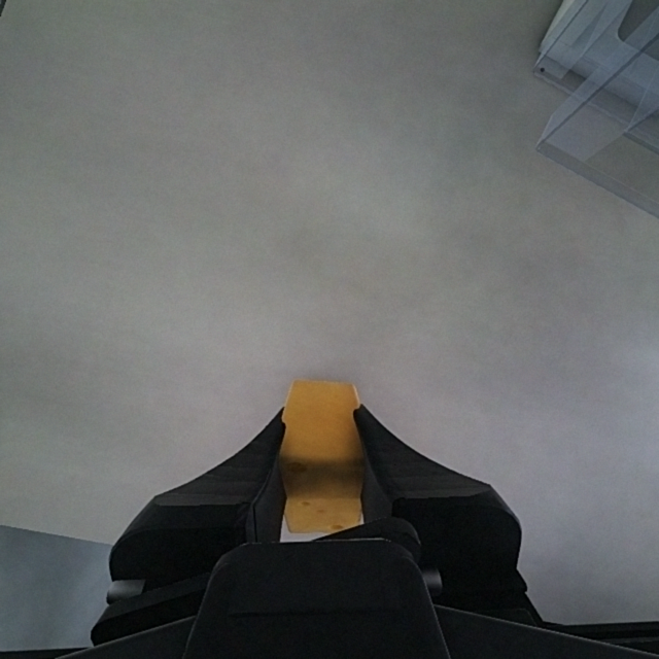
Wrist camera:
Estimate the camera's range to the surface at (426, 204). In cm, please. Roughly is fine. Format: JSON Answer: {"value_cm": 19}
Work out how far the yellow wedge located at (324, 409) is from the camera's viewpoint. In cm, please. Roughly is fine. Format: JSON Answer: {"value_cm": 11}
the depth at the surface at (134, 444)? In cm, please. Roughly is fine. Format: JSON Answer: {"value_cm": 17}
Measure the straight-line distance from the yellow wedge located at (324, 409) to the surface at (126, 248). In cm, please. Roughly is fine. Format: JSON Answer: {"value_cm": 17}
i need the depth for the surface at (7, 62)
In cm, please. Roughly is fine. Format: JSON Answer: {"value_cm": 18}
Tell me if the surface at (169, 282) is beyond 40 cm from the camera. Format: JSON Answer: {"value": false}
